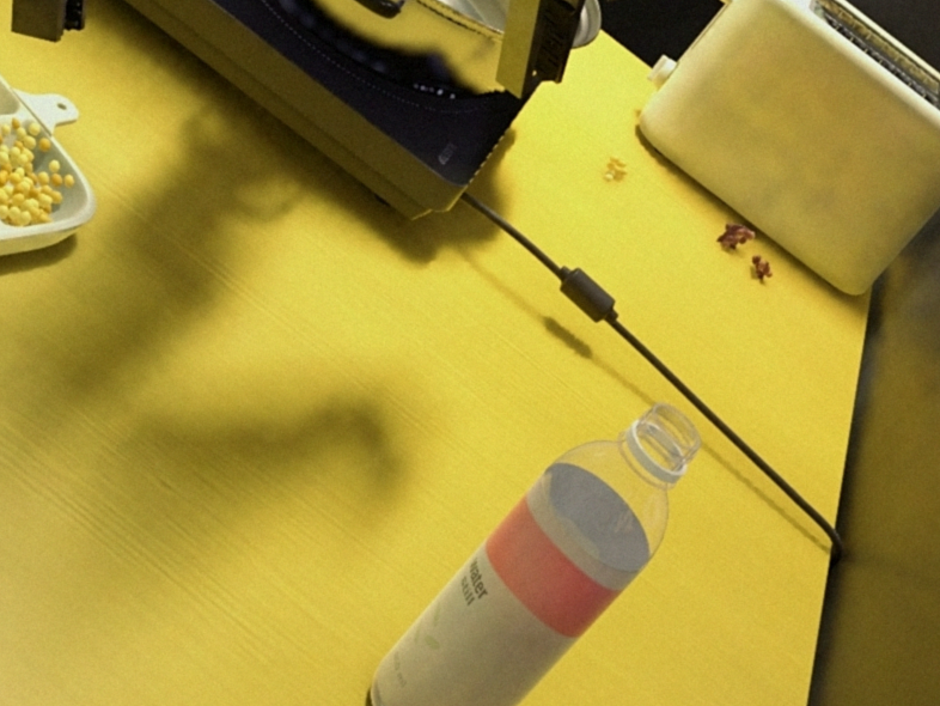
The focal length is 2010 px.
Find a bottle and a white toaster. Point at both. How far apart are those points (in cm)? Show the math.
Bottle: pixel (577, 536), depth ≈ 83.7 cm
White toaster: pixel (748, 97), depth ≈ 159.4 cm
Gap in the image plane ≈ 28.5 cm
Depth gap = 159.4 - 83.7 = 75.7 cm
Distance = √(gap in the image plane² + depth gap²) = √(28.5² + 75.7²) = 80.9 cm
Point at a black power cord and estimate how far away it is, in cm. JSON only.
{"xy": [578, 290], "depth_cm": 128.6}
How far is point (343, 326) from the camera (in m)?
1.149
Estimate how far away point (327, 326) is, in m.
1.139
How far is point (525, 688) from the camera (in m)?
0.880
